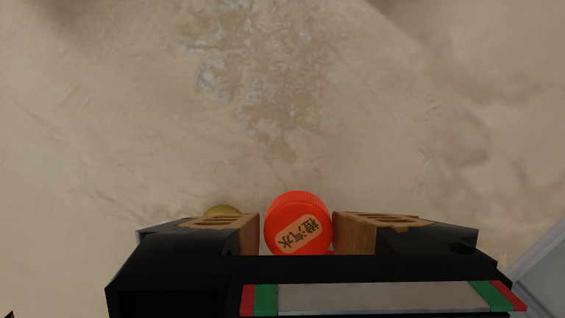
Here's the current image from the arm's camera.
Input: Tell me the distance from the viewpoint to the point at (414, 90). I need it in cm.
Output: 16.9
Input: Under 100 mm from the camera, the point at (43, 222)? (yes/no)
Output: No
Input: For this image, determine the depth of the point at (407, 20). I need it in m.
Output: 0.159
